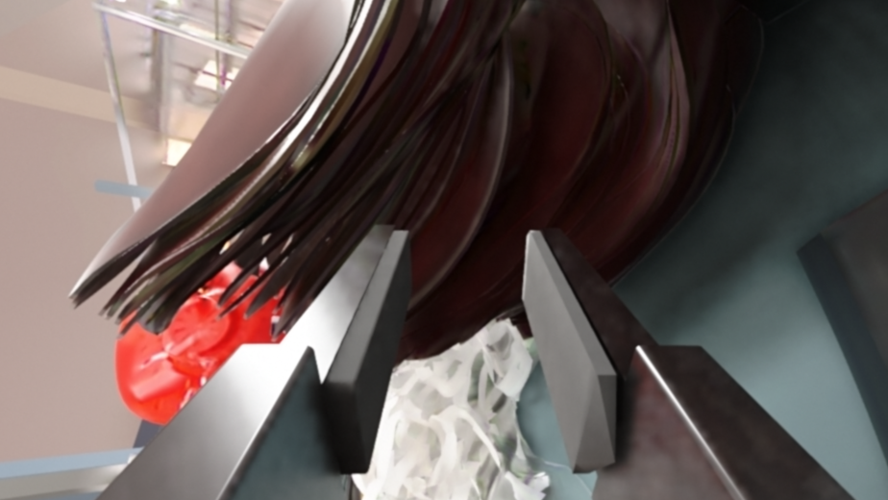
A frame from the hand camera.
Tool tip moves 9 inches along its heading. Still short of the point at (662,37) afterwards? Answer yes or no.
no
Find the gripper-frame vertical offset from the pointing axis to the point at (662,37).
up: 2.1 inches
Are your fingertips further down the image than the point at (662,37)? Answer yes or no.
yes
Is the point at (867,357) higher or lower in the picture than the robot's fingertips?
lower
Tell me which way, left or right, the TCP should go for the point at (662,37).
right
